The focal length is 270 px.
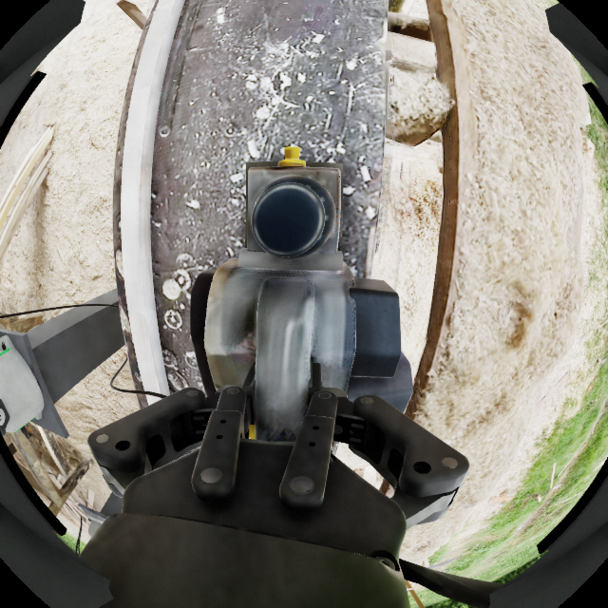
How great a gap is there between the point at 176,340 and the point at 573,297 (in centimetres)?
51.0

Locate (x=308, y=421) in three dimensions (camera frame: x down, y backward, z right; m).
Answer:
(0.042, -0.091, 0.002)

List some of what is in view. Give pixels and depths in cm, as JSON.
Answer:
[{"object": "thin pale wood strip", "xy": [150, 74], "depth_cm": 17.5}]

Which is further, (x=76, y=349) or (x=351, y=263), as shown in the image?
(x=76, y=349)

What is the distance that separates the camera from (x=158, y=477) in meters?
0.063

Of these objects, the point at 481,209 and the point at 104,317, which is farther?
the point at 104,317

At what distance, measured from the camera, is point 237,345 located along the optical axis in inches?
6.62

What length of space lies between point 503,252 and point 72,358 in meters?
0.792

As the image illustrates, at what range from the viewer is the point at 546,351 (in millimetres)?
252

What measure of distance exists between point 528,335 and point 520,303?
45mm

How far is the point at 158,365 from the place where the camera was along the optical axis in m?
0.281

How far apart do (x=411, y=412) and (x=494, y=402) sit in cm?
11.7

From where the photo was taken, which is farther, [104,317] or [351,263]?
[104,317]

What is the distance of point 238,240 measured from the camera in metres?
0.251

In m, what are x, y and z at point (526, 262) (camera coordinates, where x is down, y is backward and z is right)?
(-0.047, -0.233, 0.251)

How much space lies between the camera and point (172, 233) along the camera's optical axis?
0.819 feet

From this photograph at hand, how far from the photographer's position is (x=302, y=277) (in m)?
0.183

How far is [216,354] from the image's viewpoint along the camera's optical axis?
6.80 inches
